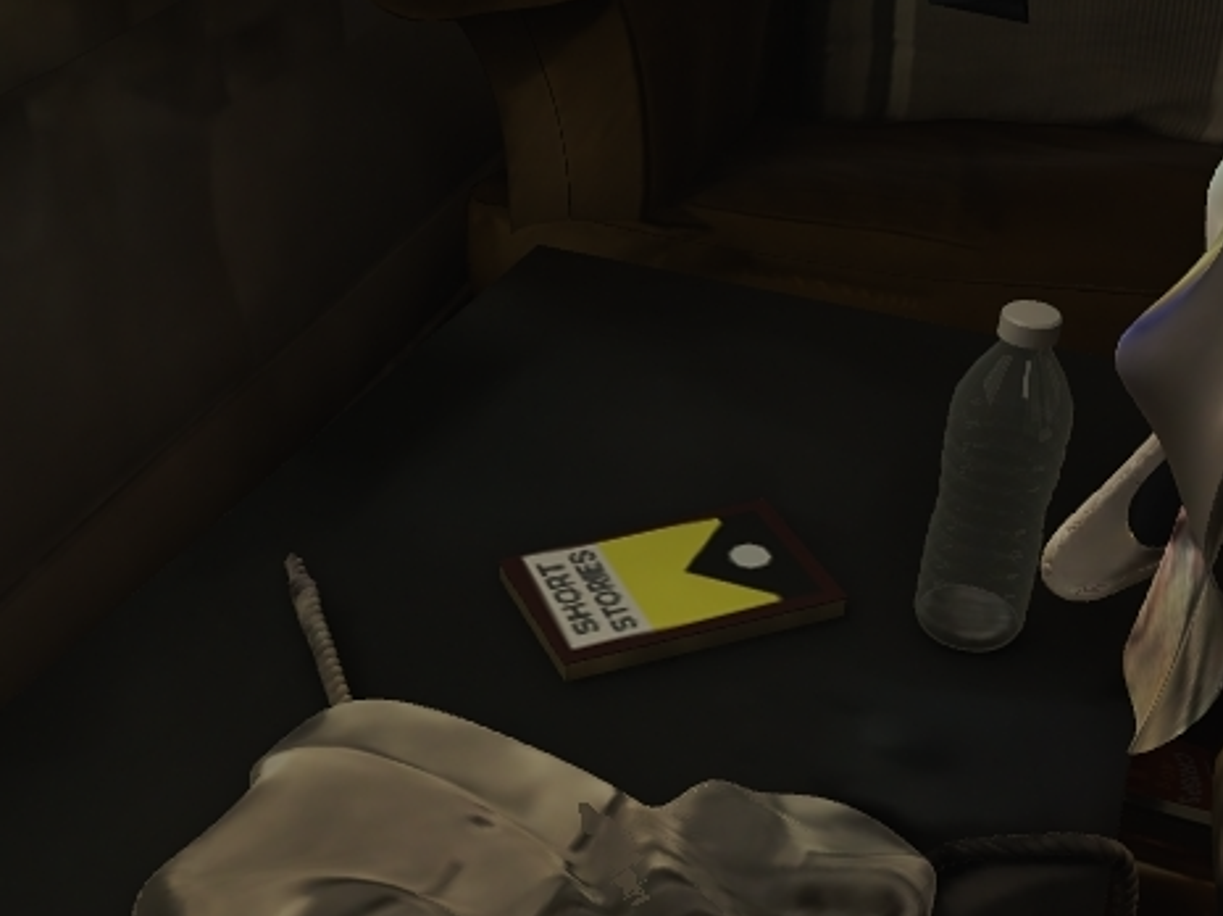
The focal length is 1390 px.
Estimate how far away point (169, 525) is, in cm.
150.6
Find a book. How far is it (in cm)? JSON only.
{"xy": [732, 572], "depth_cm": 82.0}
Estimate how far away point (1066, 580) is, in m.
0.606
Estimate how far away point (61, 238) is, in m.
1.264
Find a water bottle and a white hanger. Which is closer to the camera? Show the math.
Water bottle: pixel (1008, 390), depth ~ 69.5 cm
White hanger: pixel (1092, 538), depth ~ 59.5 cm
Comparison: 59.5 < 69.5
Closer to the camera: white hanger
